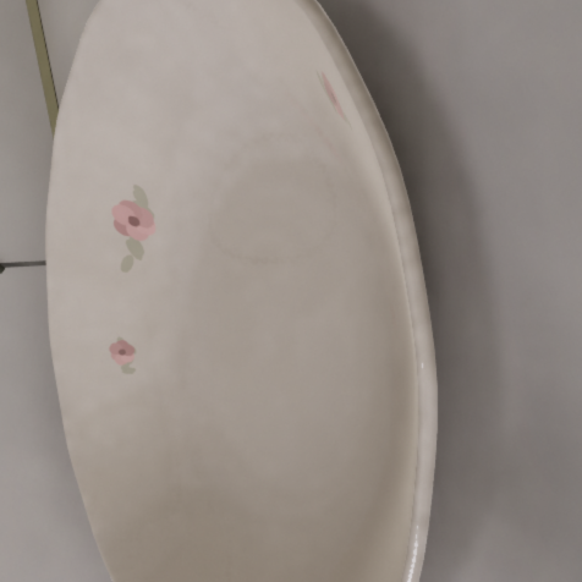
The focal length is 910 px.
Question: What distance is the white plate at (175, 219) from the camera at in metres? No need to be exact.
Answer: 0.27 m

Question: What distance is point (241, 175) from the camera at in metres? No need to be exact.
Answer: 0.25 m

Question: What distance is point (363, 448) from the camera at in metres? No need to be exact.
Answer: 0.21 m

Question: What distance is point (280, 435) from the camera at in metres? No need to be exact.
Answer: 0.24 m

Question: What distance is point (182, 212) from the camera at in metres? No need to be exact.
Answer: 0.27 m

